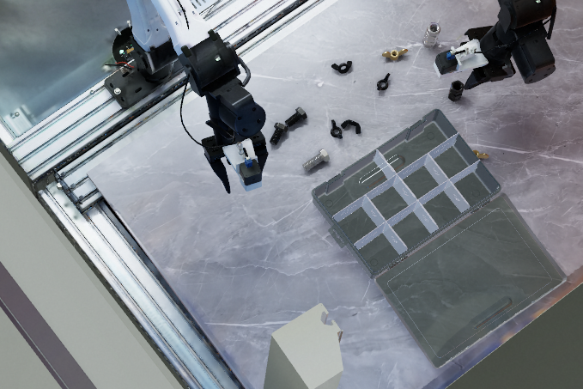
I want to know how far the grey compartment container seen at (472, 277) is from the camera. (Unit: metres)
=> 2.49 meters.
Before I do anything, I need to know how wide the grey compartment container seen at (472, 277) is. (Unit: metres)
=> 0.40 meters.
